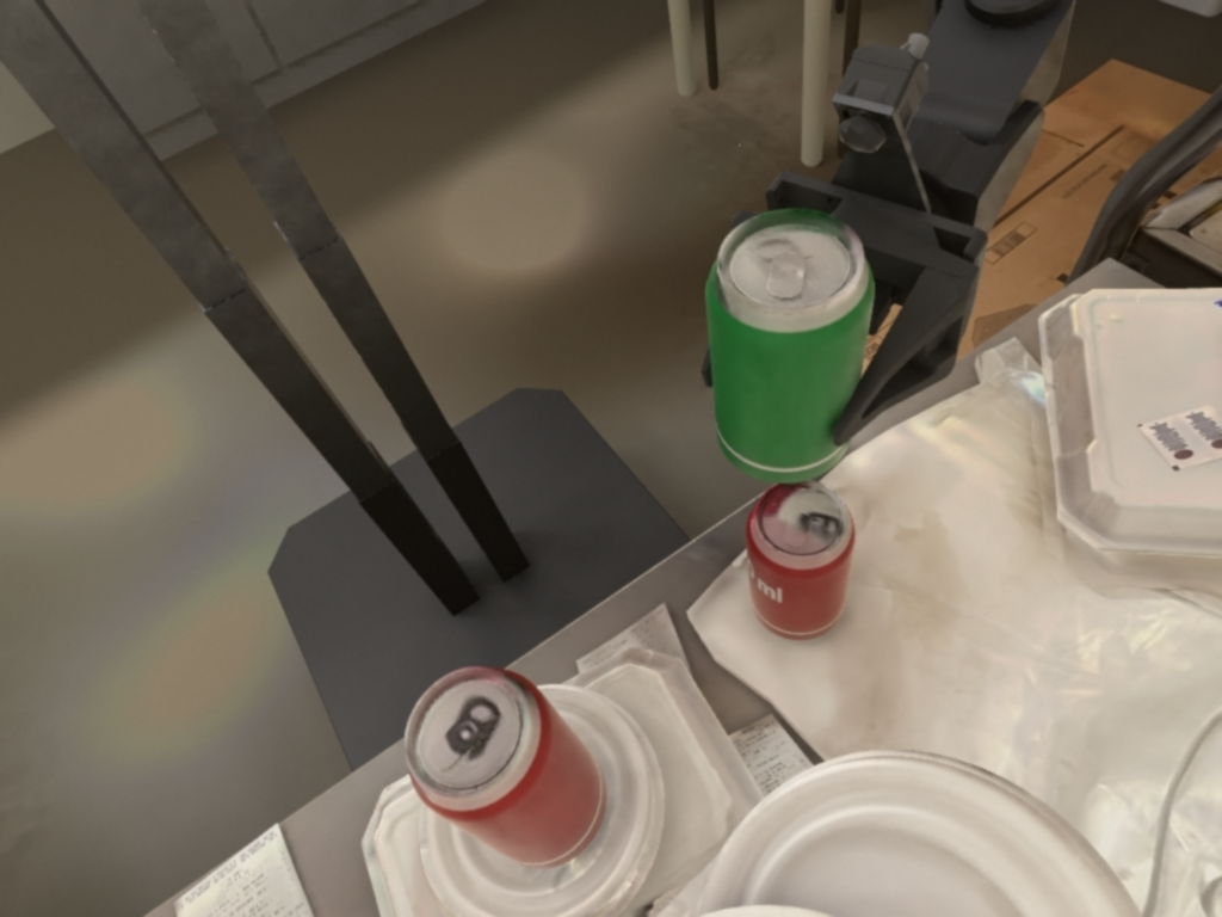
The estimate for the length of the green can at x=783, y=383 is 12 cm.
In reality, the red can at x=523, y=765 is 6 cm wide.
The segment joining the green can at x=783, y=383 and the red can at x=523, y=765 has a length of 19 cm.
